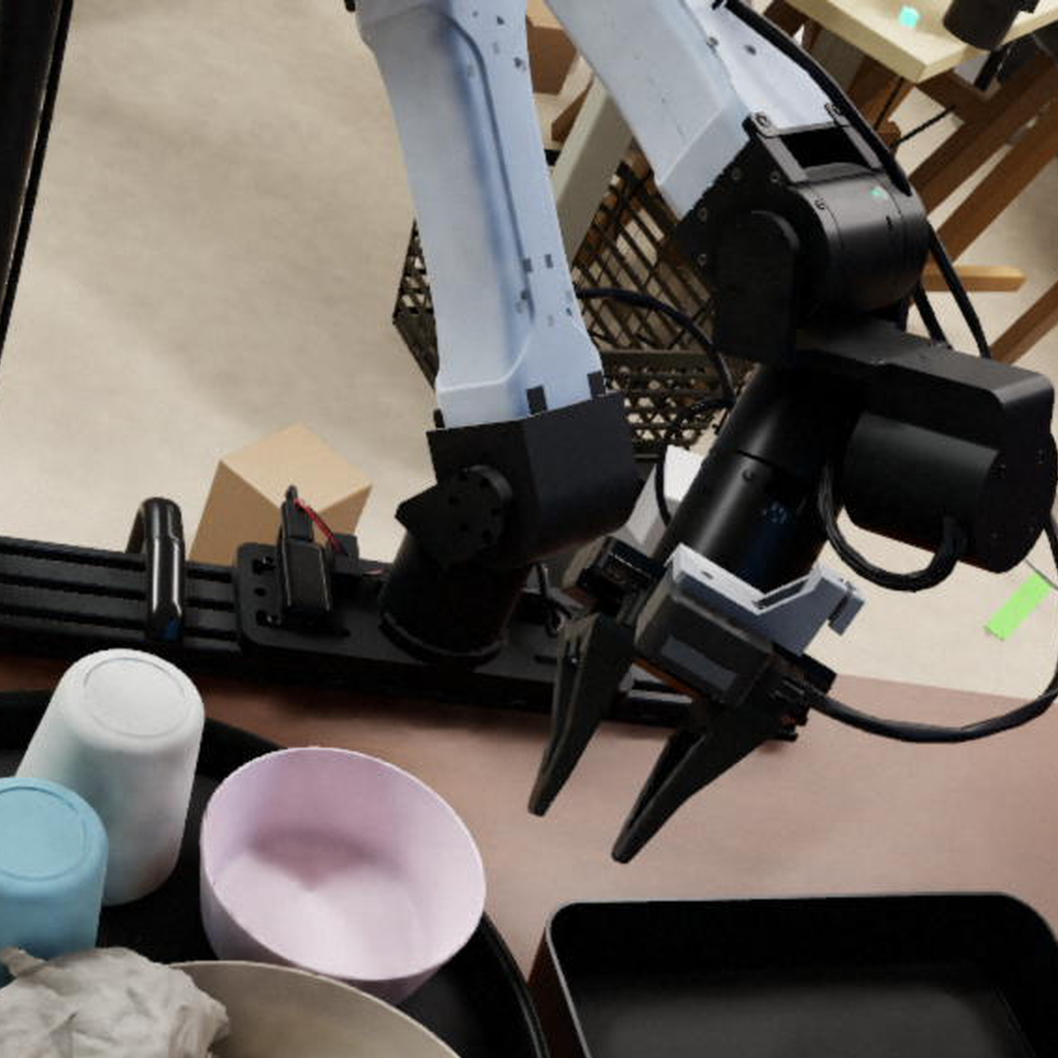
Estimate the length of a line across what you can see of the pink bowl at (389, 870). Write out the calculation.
Actual size ≈ 11.9 cm
Edges: (200, 833), (483, 908)
Size in pixels = √((483 − 200)² + (908 − 833)²) = 293 px
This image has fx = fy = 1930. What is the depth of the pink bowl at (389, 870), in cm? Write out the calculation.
Depth = focal length × actual size / size in pixels = 1930 × 11.9 / 293 = 78.4 cm
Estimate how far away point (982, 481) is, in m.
0.679
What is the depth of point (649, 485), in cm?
226.9
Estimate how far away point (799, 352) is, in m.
0.715
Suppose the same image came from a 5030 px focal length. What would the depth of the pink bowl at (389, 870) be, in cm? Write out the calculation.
Depth = focal length × actual size / size in pixels = 5030 × 11.9 / 293 = 204.3 cm
